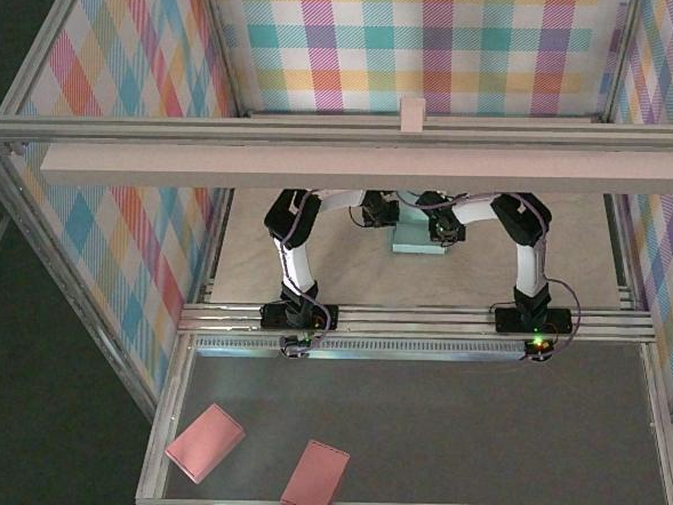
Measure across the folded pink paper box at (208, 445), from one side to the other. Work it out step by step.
Actual size ≈ 11.0 cm
Edge pixels: (189, 426), (222, 459)
Size in pixels = √((222 − 189)² + (459 − 426)²) = 47 px
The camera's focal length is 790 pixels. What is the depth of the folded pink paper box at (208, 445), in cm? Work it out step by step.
Distance from the camera = focal length × actual size / size in pixels = 790 × 11.0 / 47 = 184.9 cm
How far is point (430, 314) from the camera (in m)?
2.099
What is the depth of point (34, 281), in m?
3.047
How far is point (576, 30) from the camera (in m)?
2.336
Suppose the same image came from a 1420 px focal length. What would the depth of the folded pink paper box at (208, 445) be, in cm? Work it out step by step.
Distance from the camera = focal length × actual size / size in pixels = 1420 × 11.0 / 47 = 332.3 cm
